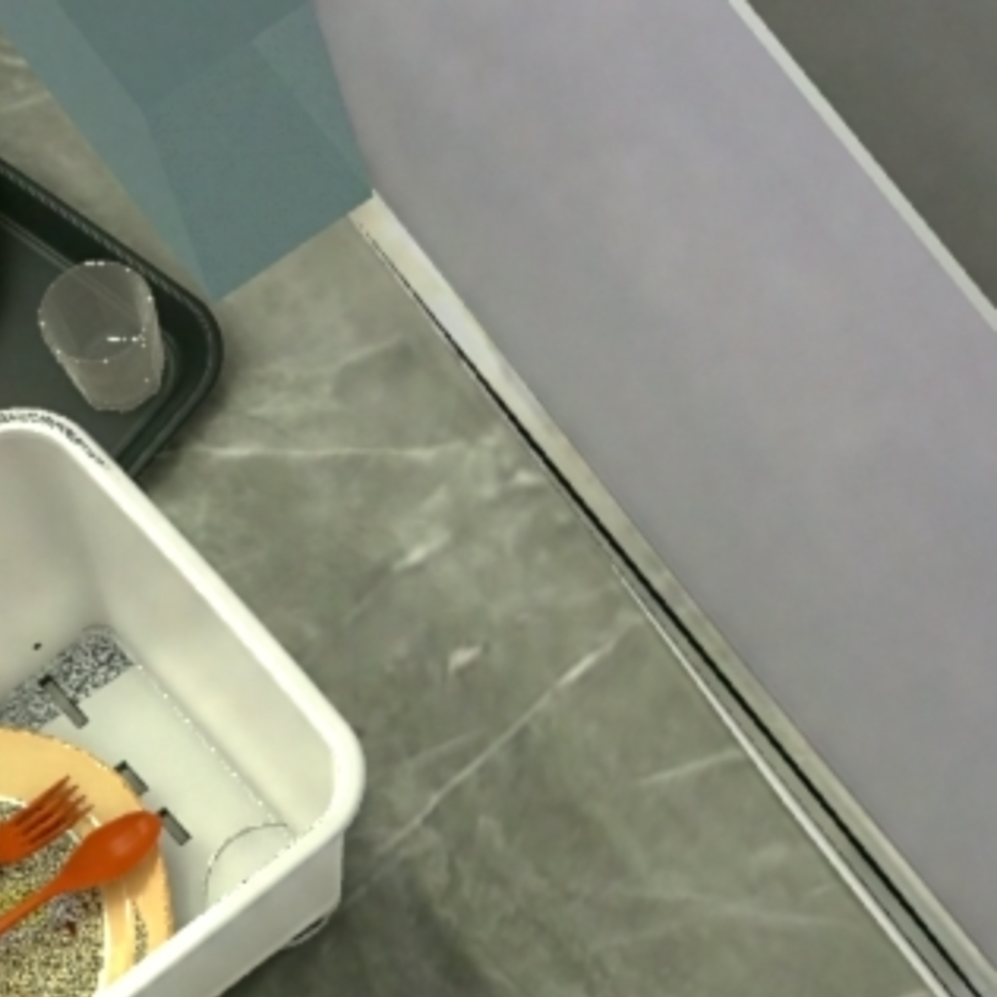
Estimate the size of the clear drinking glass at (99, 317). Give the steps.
Real span: about 7.6 cm
Edge pixels: (68, 271), (151, 395)
Apparent span = sqrt((151 - 68)^2 + (395 - 271)^2) = 149 px
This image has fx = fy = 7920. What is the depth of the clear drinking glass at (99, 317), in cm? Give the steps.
Distance = focal length * real span / apparent span = 7920 * 7.6 / 149 = 404.0 cm
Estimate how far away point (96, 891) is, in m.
3.74
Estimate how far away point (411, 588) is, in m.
3.80
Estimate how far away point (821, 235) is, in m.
2.99
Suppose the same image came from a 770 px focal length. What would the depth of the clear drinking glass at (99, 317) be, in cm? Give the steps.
Distance = focal length * real span / apparent span = 770 * 7.6 / 149 = 39.3 cm
